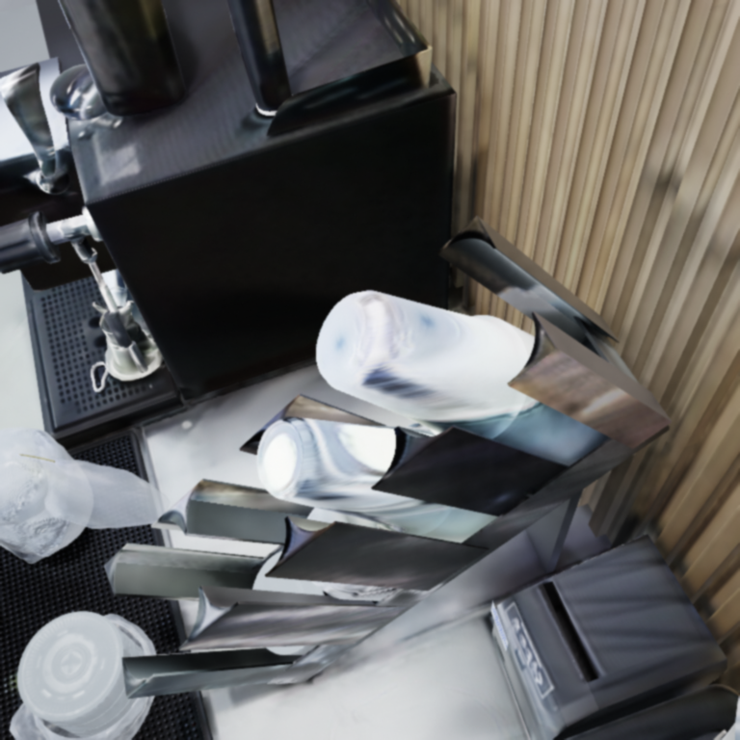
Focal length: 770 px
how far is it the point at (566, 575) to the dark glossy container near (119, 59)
24.4 inches
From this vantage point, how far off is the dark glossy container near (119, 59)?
27.9 inches
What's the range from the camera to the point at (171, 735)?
29.7 inches
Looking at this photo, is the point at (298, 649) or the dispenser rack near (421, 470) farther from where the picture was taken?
the point at (298, 649)
